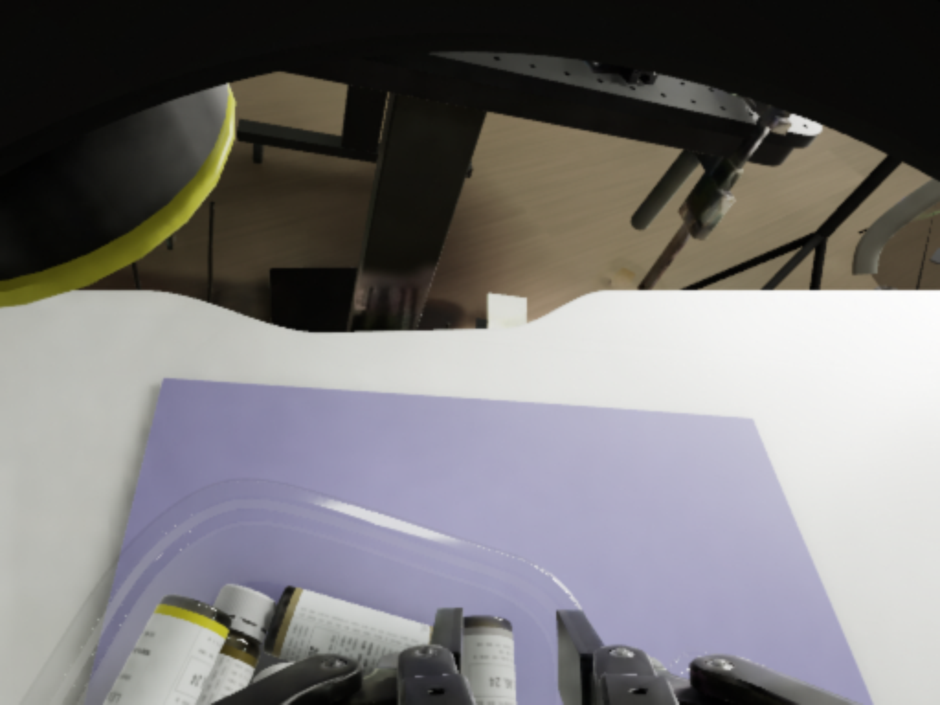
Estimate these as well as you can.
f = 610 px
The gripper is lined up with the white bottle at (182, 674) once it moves 0.095 m left and 0.011 m down.
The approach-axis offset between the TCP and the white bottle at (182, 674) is 0.009 m.
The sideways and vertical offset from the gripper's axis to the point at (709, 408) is 0.133 m right and 0.073 m up.
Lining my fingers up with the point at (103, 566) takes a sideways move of 0.151 m left.
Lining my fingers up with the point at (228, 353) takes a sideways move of 0.131 m left.
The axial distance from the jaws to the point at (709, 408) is 0.190 m.
